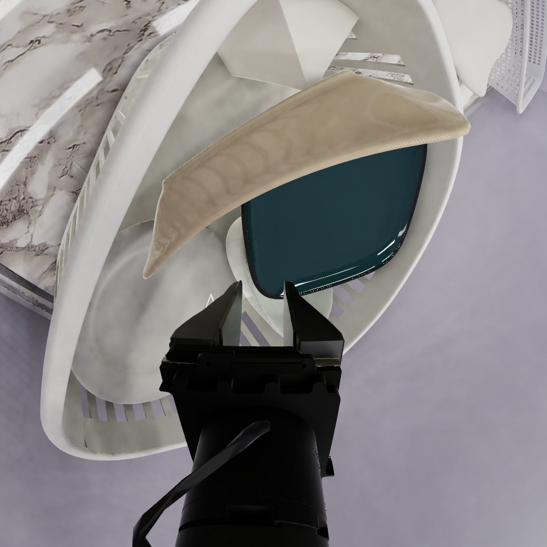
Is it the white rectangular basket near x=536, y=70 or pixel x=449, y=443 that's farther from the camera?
The white rectangular basket near x=536, y=70, I'd say.
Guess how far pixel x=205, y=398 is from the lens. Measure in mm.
118 millimeters from the camera.
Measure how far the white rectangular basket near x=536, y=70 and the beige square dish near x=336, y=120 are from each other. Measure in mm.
Around 904 millimeters, point to point.
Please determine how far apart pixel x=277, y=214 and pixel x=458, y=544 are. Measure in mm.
Roughly 457 millimeters.
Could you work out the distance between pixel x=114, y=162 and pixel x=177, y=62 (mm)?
Best guess: 36 millimeters.
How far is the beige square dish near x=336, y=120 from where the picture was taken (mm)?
It's about 106 millimeters away.
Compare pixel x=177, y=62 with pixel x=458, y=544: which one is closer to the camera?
Pixel x=177, y=62, by the look of it.
